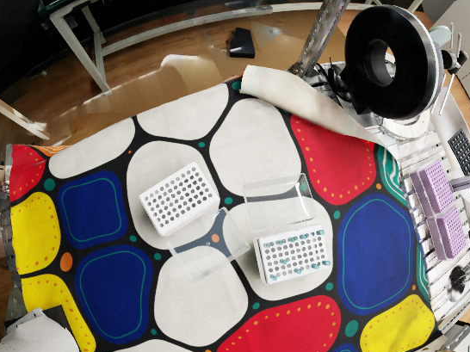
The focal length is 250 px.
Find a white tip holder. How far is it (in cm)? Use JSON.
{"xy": [204, 242], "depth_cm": 44.6}
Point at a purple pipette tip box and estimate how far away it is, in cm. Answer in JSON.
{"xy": [423, 181], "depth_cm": 43.9}
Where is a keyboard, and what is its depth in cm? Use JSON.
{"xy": [460, 151], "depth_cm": 49.9}
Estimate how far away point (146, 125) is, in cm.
48.3
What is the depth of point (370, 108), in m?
0.448
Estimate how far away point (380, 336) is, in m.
0.438
